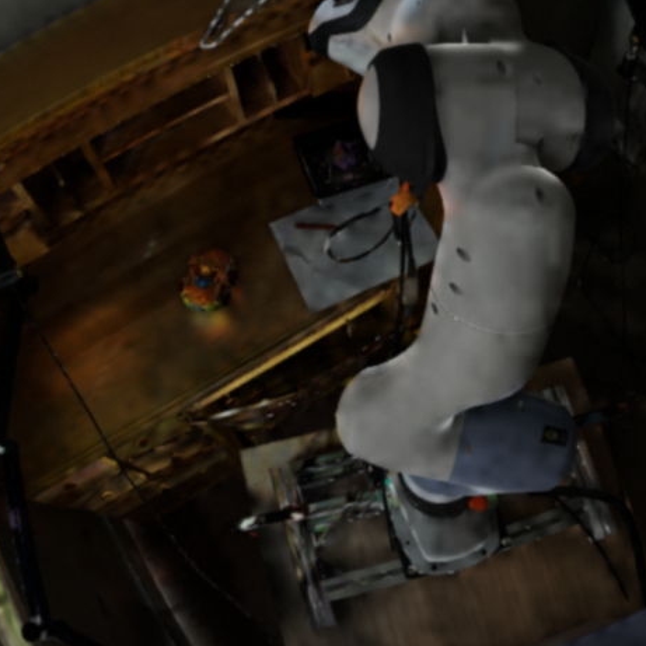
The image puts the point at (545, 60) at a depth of 41.4 centimetres.
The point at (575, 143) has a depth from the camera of 42.7 centimetres.
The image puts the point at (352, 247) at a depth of 112.5 centimetres.
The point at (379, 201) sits 116.1 centimetres from the camera.
